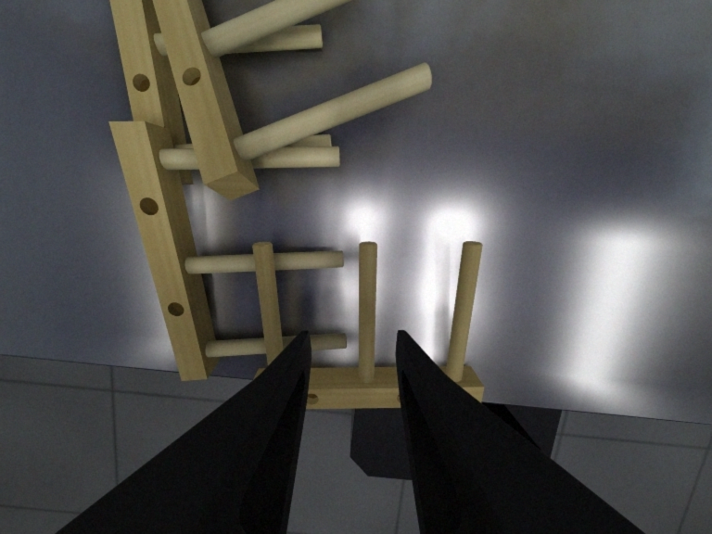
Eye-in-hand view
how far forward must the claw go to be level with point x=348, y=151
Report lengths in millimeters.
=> approx. 86 mm
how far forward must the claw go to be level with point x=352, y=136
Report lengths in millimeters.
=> approx. 88 mm
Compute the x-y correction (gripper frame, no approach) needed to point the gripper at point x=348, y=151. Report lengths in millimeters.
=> left: 3 mm; up: 63 mm
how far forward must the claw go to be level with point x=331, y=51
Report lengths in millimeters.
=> approx. 104 mm
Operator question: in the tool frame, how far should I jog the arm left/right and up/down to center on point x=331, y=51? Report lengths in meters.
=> left: 0.012 m; up: 0.111 m
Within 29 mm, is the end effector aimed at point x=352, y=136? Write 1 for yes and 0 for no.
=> 0
